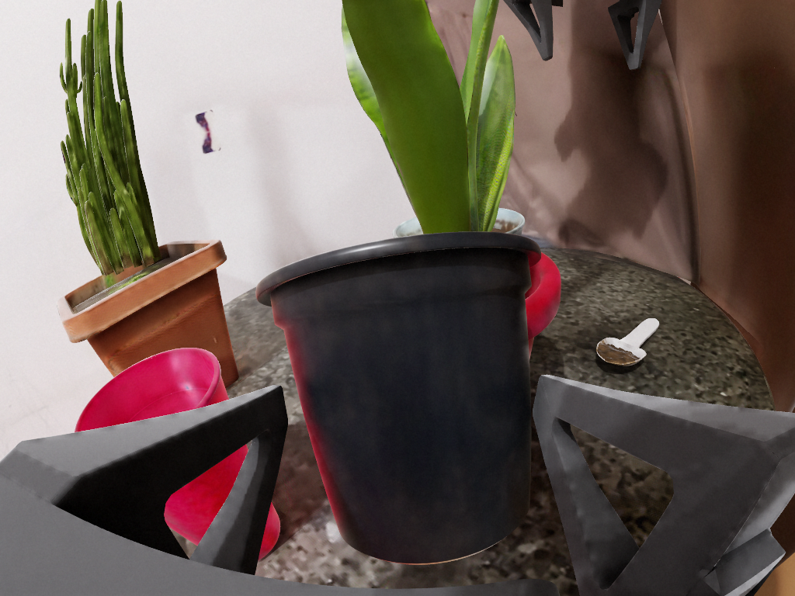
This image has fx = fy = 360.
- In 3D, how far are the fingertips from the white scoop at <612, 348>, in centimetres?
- 27.4 cm.
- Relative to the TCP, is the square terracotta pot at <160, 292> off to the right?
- Nope.
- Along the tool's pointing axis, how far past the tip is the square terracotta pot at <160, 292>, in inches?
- 6.5 in.
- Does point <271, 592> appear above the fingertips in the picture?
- Nope.
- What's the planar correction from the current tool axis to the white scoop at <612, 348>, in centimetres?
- 19.6 cm to the right and 7.3 cm down.
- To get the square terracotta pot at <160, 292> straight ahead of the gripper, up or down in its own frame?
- Down.
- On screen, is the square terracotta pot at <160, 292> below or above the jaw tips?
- Above.
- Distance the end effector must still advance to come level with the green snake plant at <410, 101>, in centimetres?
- 7.2 cm.
